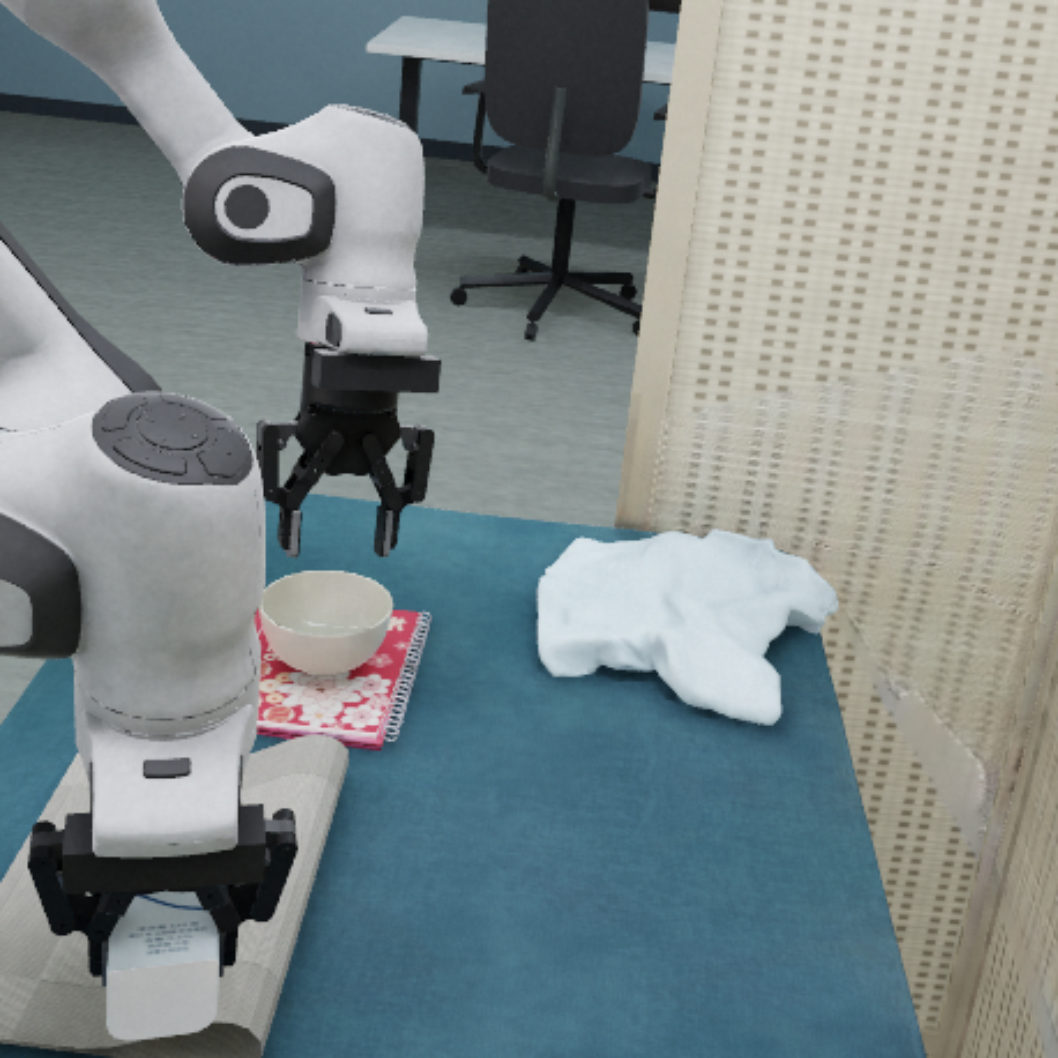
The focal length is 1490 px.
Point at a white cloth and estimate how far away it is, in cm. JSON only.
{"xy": [650, 617], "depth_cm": 142.4}
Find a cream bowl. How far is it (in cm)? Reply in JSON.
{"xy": [315, 624], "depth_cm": 135.5}
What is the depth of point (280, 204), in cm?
107.1
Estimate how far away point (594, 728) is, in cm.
128.4
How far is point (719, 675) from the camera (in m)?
1.320
